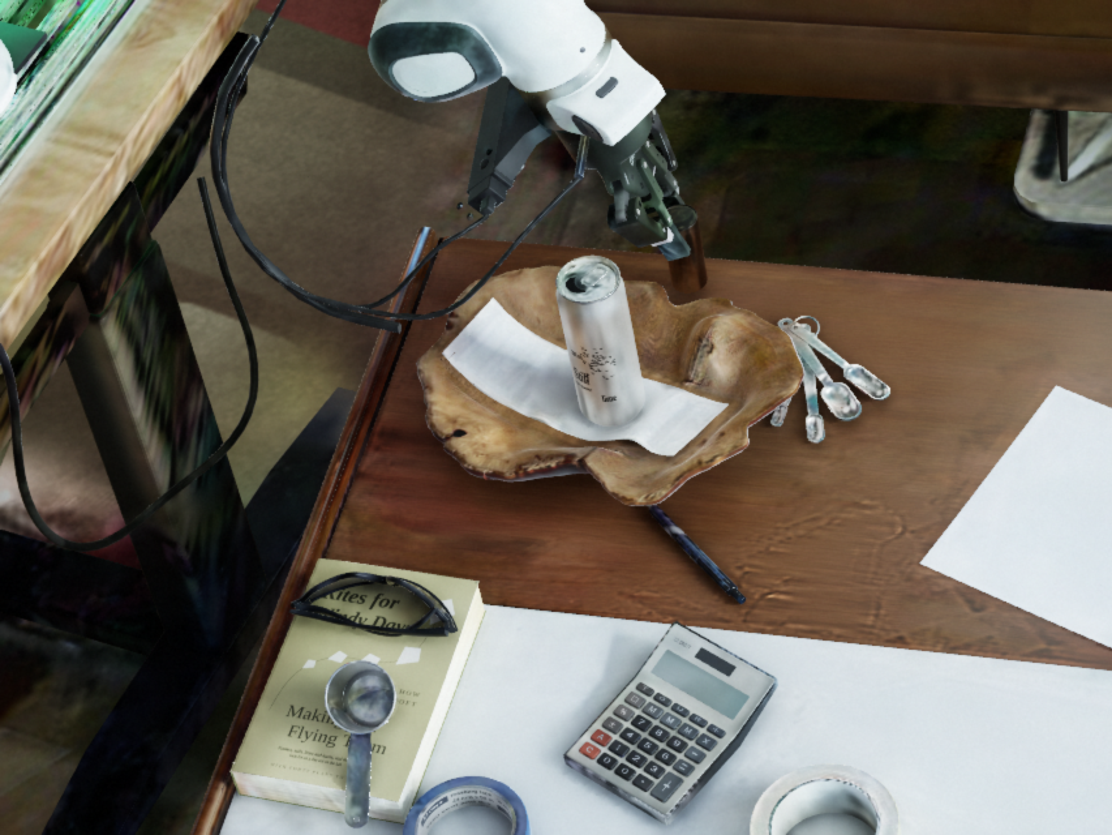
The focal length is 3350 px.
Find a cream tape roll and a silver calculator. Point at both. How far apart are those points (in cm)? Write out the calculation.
Cream tape roll: at (807, 796), depth ~ 248.9 cm
Silver calculator: at (679, 749), depth ~ 254.5 cm
Gap in the image plane ~ 9.9 cm
Depth gap = 254.5 - 248.9 = 5.6 cm
Total distance = sqrt(gap in the image plane**2 + depth gap**2) = sqrt(9.9**2 + 5.6**2) = 11.4 cm
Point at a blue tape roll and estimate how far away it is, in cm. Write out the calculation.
Pixel: (420, 814)
Opposite edges: (413, 805), (525, 805)
Apparent size = 525 - 413 = 112 px
Physical size ~ 8.6 cm
Distance from the camera = focal length * physical size / apparent size = 3350 * 8.6 / 112 = 257.2 cm
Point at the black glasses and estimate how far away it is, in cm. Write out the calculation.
Pixel: (340, 583)
Opposite edges: (309, 590), (453, 619)
Apparent size = sqrt((453 - 309)**2 + (619 - 590)**2) = 147 px
Physical size ~ 12.0 cm
Distance from the camera = focal length * physical size / apparent size = 3350 * 12.0 / 147 = 273.5 cm
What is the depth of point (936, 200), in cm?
349.1
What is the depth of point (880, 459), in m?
2.734
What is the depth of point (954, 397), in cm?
276.9
